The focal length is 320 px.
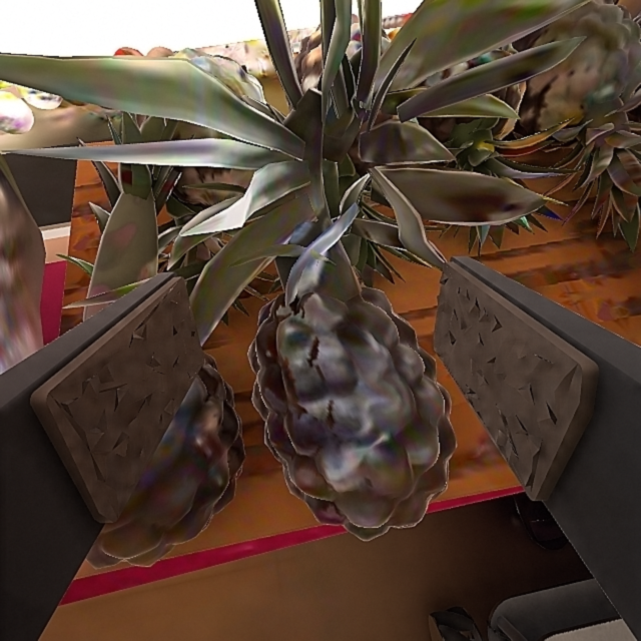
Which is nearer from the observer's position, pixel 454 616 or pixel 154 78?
pixel 154 78

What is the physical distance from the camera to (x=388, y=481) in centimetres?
10.3

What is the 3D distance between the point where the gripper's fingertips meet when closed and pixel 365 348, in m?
0.033

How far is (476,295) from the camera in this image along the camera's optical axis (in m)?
0.061

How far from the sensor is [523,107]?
24.5cm

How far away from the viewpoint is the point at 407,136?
4.59 inches

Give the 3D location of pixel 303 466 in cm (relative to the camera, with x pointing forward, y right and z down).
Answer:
(11.2, -0.6, 5.1)

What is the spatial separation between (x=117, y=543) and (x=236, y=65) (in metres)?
0.246

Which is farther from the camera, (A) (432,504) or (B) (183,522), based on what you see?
(A) (432,504)

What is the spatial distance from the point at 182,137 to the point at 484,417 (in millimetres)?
192

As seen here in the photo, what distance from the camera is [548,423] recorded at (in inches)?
1.70

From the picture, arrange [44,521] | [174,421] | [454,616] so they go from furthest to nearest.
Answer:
[454,616] > [174,421] > [44,521]

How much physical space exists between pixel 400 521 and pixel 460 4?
0.167 metres

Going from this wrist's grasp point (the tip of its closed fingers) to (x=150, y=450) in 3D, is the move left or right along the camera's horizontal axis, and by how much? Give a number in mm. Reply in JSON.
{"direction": "left", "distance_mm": 30}

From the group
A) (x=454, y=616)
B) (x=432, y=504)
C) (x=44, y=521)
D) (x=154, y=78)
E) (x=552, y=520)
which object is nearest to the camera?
(x=44, y=521)

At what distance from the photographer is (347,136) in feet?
0.366

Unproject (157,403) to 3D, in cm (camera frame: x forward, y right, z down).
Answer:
(6.2, -3.1, 1.6)

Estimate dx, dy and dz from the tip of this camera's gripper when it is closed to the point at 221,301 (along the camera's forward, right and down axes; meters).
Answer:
(0.035, -0.035, -0.005)

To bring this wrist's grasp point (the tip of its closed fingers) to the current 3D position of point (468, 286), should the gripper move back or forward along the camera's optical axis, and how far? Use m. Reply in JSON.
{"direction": "back", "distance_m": 0.018}

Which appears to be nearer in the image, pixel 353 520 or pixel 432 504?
pixel 353 520

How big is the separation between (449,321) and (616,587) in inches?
1.94

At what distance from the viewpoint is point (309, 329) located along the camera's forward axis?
0.364 feet

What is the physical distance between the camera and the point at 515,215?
0.117 meters

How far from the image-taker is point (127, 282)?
5.66 inches

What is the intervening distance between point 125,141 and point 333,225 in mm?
112

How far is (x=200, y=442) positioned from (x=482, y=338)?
119 mm

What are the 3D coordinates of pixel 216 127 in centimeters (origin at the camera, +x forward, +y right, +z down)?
(8.4, -2.7, -5.1)
